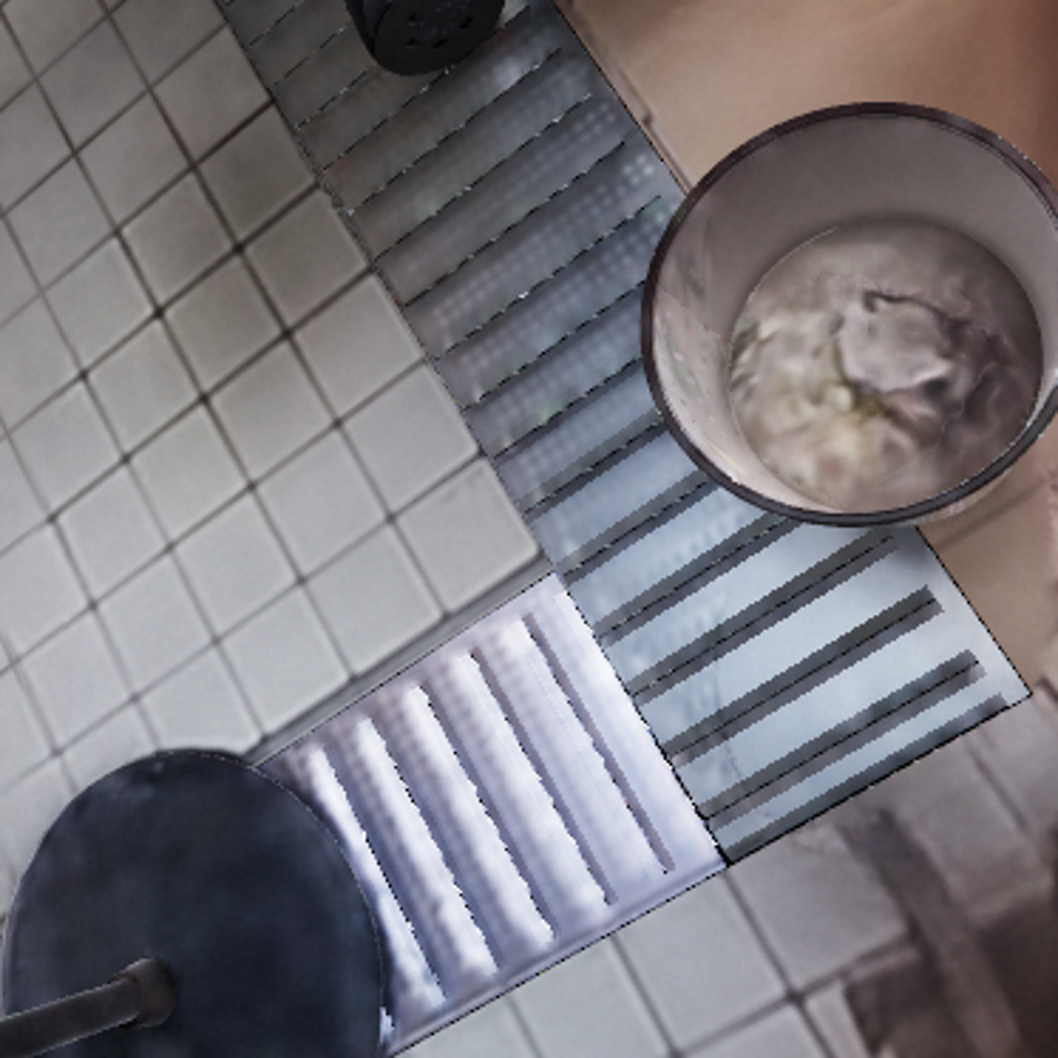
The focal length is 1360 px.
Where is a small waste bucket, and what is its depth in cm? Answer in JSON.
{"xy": [690, 353], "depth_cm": 95.1}
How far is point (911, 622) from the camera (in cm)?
108.5
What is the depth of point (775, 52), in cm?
118.6
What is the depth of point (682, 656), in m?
1.154
